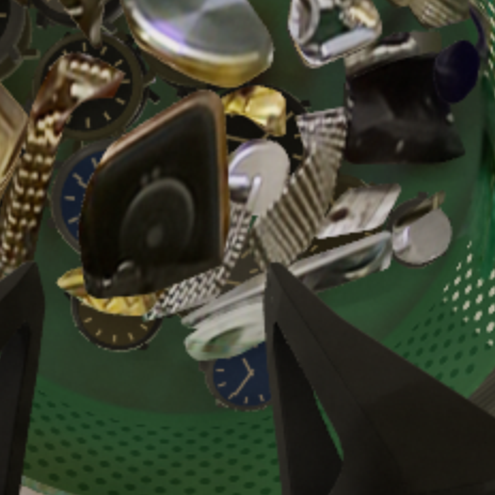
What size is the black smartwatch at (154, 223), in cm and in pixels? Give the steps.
Physical size ≈ 4.8 cm
Opposite edges: (149, 119), (158, 289)
Apparent size = sqrt((158 - 149)^2 + (289 - 119)^2) = 170 px
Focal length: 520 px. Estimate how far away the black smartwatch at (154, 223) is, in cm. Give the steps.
Distance from the camera = focal length * physical size / apparent size = 520 * 4.8 / 170 = 14.7 cm
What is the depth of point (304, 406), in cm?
10.5
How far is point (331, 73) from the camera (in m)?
0.171
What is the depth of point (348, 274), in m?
0.167
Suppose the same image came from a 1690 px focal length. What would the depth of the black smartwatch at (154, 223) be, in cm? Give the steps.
Distance from the camera = focal length * physical size / apparent size = 1690 * 4.8 / 170 = 47.7 cm
